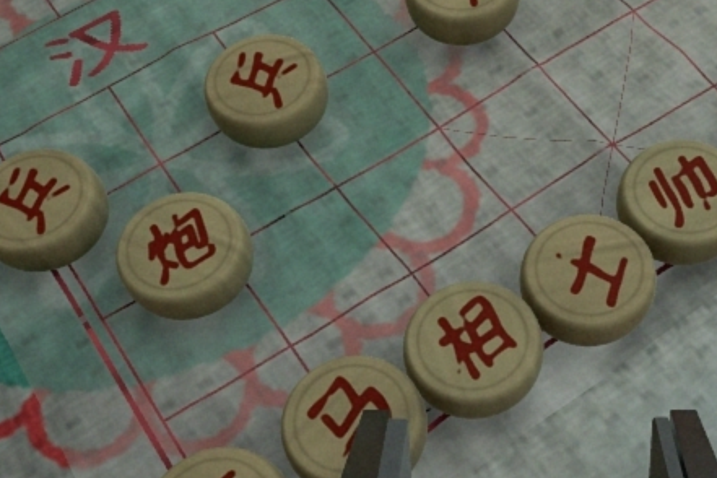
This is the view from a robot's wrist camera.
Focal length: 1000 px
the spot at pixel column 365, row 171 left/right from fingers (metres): 0.04 to the left
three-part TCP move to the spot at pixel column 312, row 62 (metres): 0.05 to the left / 0.04 up / 0.10 forward
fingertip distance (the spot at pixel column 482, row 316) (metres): 0.05
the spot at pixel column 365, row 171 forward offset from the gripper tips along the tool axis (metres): 0.09
